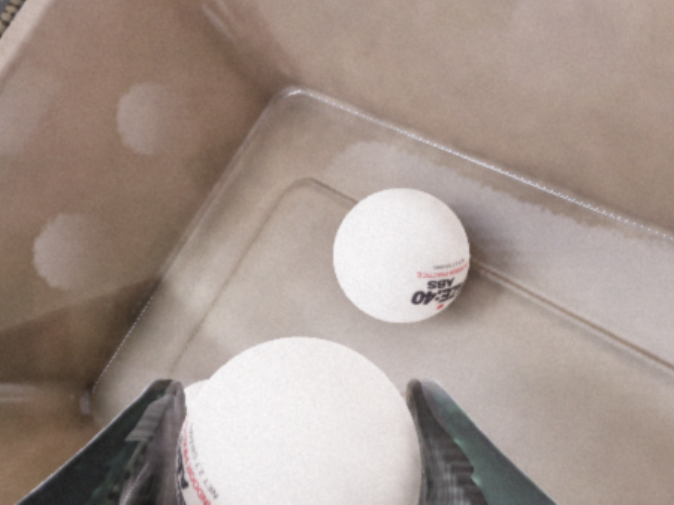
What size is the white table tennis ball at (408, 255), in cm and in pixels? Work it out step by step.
Actual size ≈ 3.8 cm
Opposite edges: (333, 255), (469, 255)
Size in the image = 469 − 333 = 136 px
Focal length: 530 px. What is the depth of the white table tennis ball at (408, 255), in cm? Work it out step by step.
Depth = focal length × actual size / size in the image = 530 × 3.8 / 136 = 14.8 cm
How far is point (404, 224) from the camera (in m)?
0.143
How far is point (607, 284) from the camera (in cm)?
15.1
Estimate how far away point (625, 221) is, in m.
0.154
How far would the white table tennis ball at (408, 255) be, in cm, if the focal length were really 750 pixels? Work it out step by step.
Depth = focal length × actual size / size in the image = 750 × 3.8 / 136 = 21.0 cm
